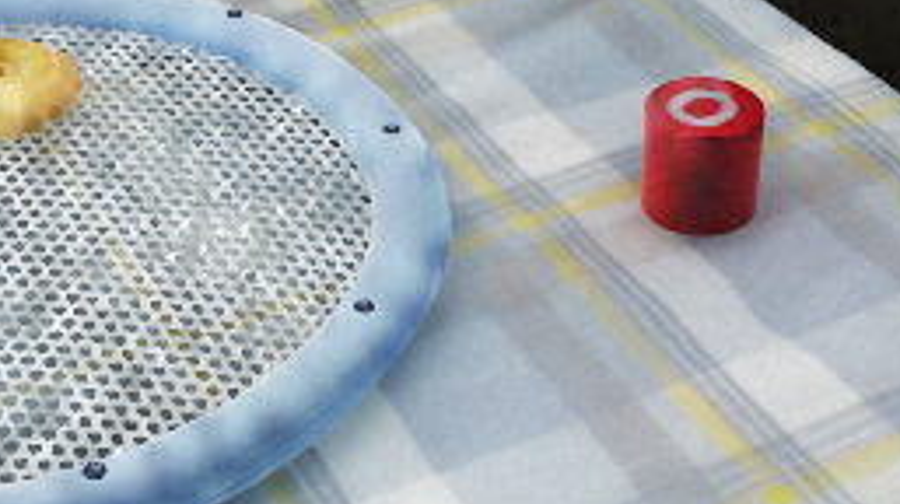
The red cylinder at pixel (677, 173) is approximately 0.029 m in width.
Of the two, the blue racket at pixel (169, 463) and the red cylinder at pixel (677, 173), the one nearest the camera is the blue racket.
In the real scene, the red cylinder at pixel (677, 173) and the blue racket at pixel (169, 463) are separated by 0.145 m, point to point.
